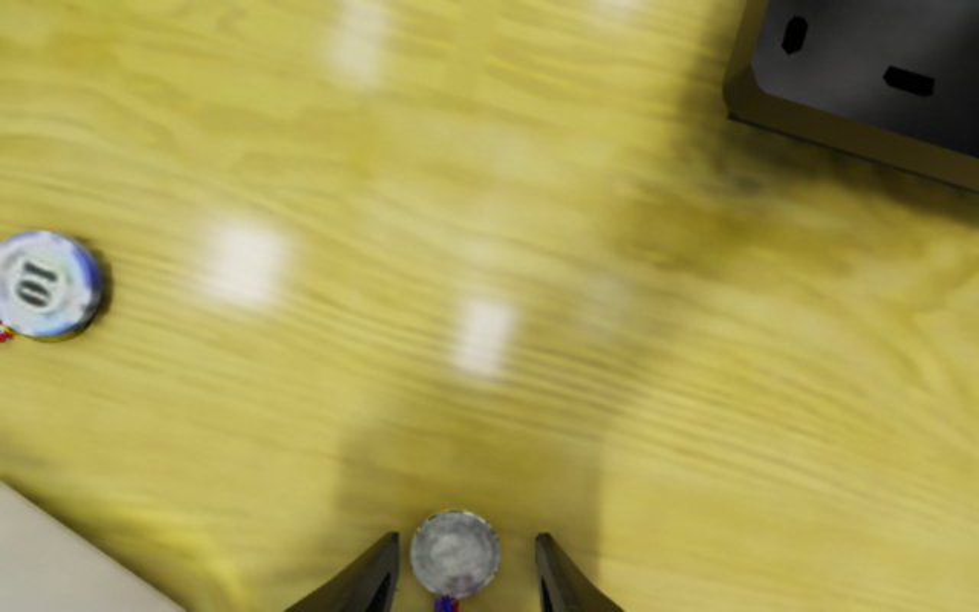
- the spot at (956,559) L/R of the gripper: right
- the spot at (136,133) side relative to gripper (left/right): left
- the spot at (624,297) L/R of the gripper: right
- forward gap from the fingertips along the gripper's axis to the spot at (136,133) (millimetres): 9
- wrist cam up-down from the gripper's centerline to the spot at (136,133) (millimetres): up by 161
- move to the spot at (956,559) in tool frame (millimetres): right by 206, down by 13 and forward by 8
